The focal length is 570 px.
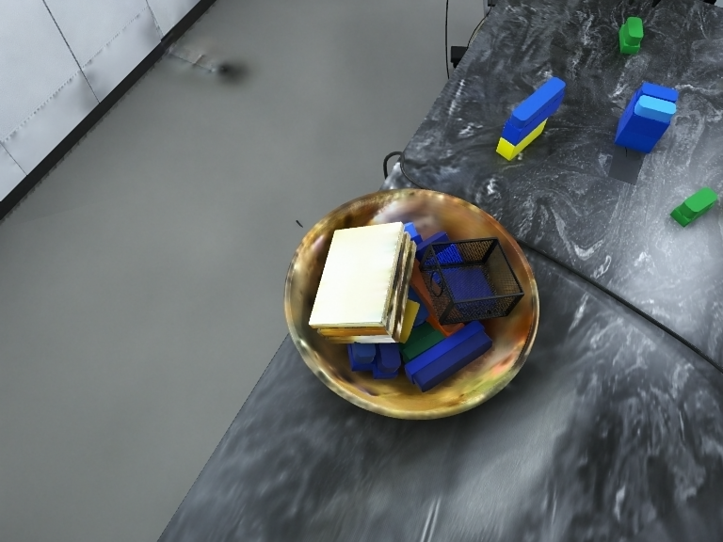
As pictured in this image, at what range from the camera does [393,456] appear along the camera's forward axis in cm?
77.4

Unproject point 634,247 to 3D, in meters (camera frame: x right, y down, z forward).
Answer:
(0.447, -0.038, 0.933)

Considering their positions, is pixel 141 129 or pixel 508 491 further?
pixel 141 129

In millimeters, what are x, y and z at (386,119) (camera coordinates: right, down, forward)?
(103, -628, 2350)

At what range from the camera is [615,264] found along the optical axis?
0.918 m

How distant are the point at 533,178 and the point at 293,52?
1.832 meters

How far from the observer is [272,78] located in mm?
2450

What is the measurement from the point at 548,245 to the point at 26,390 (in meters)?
1.669

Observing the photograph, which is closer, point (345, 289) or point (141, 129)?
point (345, 289)

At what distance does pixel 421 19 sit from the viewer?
2.640 m

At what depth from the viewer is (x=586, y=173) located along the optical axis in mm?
1005

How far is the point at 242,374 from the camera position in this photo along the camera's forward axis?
1831mm

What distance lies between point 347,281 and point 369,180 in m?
1.466

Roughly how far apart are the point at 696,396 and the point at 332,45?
2.189 metres

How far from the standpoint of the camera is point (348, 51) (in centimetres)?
253.5

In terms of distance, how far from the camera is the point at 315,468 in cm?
76.6

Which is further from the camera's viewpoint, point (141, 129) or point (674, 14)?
point (141, 129)
